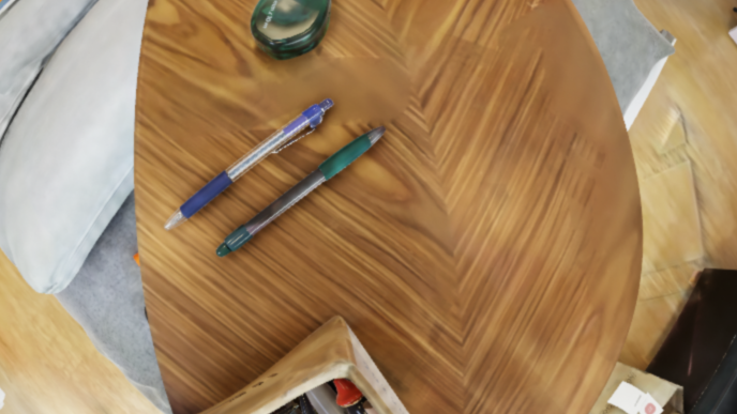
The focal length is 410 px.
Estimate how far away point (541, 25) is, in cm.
26.8
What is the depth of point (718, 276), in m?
1.07
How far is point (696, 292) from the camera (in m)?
1.14
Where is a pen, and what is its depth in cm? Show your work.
Pixel: (360, 142)
Endpoints: (216, 254), (384, 126)
Size in pixels = sqrt((384 - 216)**2 + (254 - 126)**2) = 211 px
Actual size ~ 13.8 cm
Depth = focal length * actual size / size in pixels = 410 * 13.8 / 211 = 26.8 cm
